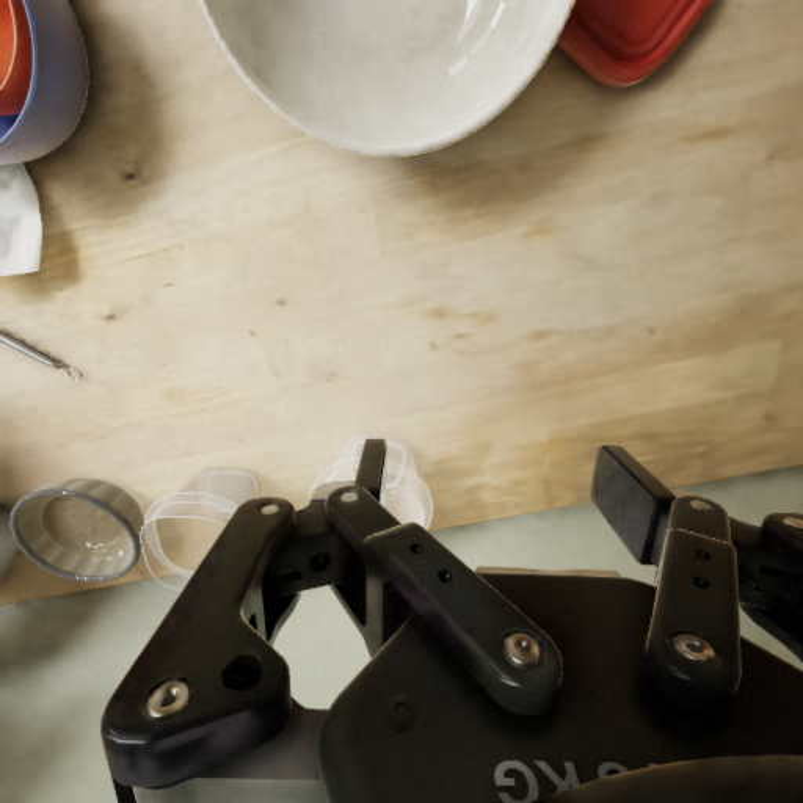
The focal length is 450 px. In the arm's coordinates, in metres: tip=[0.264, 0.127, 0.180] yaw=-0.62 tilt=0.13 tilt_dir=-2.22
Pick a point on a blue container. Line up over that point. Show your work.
Blue container: pixel (30, 141)
Going straight down, the gripper lands at: (457, 345)
Error right in the image ≈ -0.204 m
Error up in the image ≈ 0.102 m
Image right, in the arm's axes = (cos(yaw), sin(yaw)) = (cos(-0.62), sin(-0.62)) = (0.814, -0.581)
Image up, in the arm's axes = (-sin(yaw), cos(yaw)) = (0.581, 0.814)
Move = error right * image right + error up * image up = -0.204 * (0.814, -0.581) + 0.102 * (0.581, 0.814) = (-0.107, 0.202) m
New position = tip + move = (0.264, 0.127) + (-0.107, 0.202) = (0.157, 0.329) m
Distance to move = sqrt((-0.107)^2 + 0.202^2) = 0.229 m
Already lined up (within 0.02 m)? 0.229 >= 0.02, so no
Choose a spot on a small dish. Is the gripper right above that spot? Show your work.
Small dish: pixel (43, 530)
Going straight down, the gripper lands at: (457, 345)
Error right in the image ≈ -0.298 m
Error up in the image ≈ -0.152 m
Image right, in the arm's axes = (cos(yaw), sin(yaw)) = (cos(-0.62), sin(-0.62)) = (0.814, -0.581)
Image up, in the arm's axes = (-sin(yaw), cos(yaw)) = (0.581, 0.814)
Move = error right * image right + error up * image up = -0.298 * (0.814, -0.581) + (-0.152) * (0.581, 0.814) = (-0.331, 0.049) m
New position = tip + move = (0.264, 0.127) + (-0.331, 0.049) = (-0.067, 0.176) m
Distance to move = sqrt((-0.331)^2 + 0.049^2) = 0.335 m
Lined up (within 0.02 m)? 0.335 >= 0.02, so no
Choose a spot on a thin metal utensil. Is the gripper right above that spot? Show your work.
Thin metal utensil: pixel (38, 356)
Going straight down, the gripper lands at: (457, 345)
Error right in the image ≈ -0.260 m
Error up in the image ≈ -0.014 m
Image right, in the arm's axes = (cos(yaw), sin(yaw)) = (cos(-0.62), sin(-0.62)) = (0.814, -0.581)
Image up, in the arm's axes = (-sin(yaw), cos(yaw)) = (0.581, 0.814)
Move = error right * image right + error up * image up = -0.260 * (0.814, -0.581) + (-0.014) * (0.581, 0.814) = (-0.220, 0.140) m
New position = tip + move = (0.264, 0.127) + (-0.220, 0.140) = (0.044, 0.267) m
Distance to move = sqrt((-0.220)^2 + 0.140^2) = 0.261 m
Lined up (within 0.02 m)? 0.261 >= 0.02, so no
